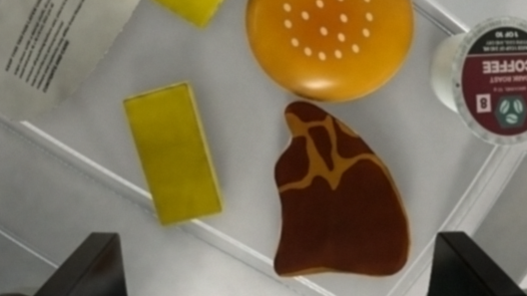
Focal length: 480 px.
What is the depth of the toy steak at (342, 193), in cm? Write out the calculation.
Physical span ≈ 7.1 cm
Opposite edges: (342, 120), (342, 272)
Span in the image = 272 - 120 = 152 px
Distance = focal length · physical span / span in the image = 480 · 7.1 / 152 = 22.4 cm
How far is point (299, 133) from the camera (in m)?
0.201
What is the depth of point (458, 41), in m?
0.173
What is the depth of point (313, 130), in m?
0.201
